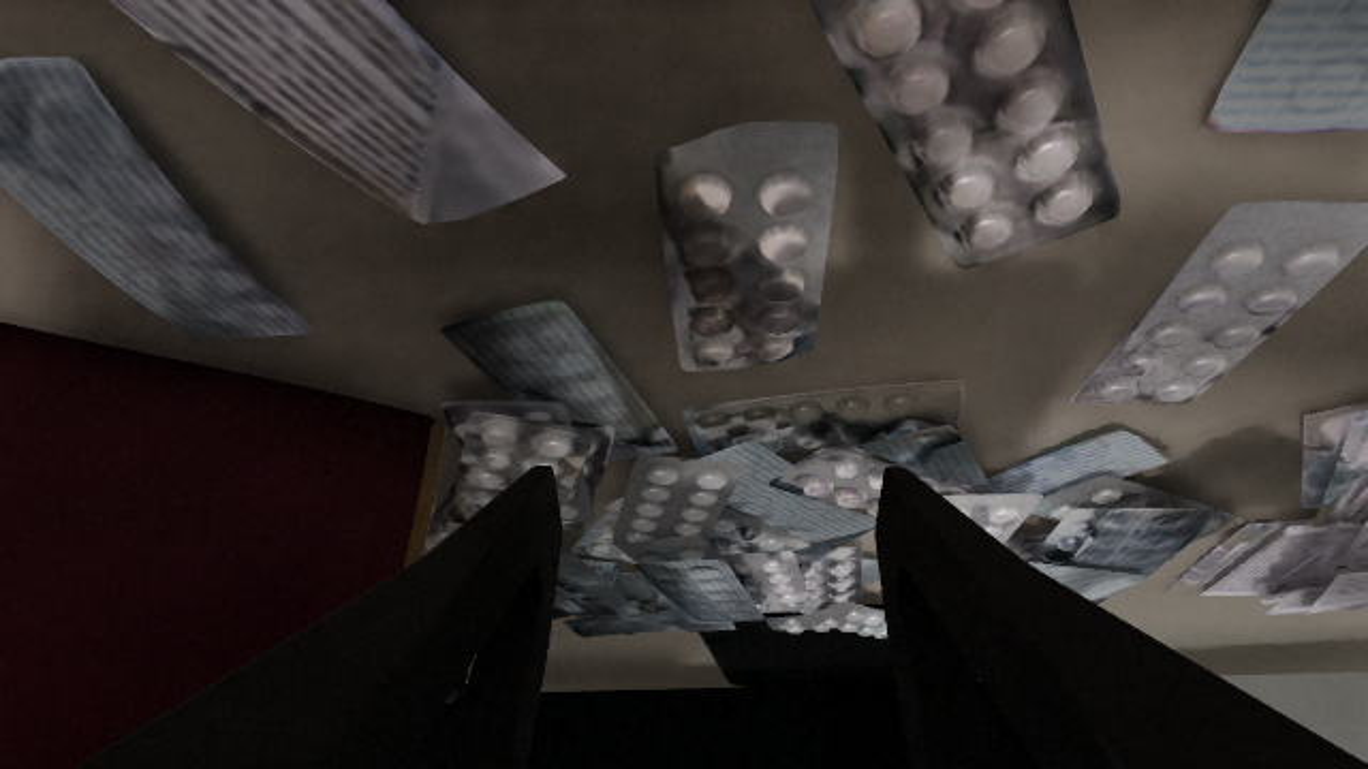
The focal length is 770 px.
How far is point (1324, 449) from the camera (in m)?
0.238
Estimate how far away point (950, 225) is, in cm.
16.0
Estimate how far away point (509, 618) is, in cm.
10.5
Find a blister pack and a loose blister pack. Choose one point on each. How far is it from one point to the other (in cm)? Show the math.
Blister pack: pixel (661, 507), depth ~ 26.0 cm
Loose blister pack: pixel (732, 274), depth ~ 17.3 cm
Difference across the image ~ 6.9 cm
Depth difference = 26.0 - 17.3 = 8.7 cm
Distance = sqrt(difference across the image**2 + depth difference**2) = sqrt(6.9**2 + 8.7**2) = 11.1 cm
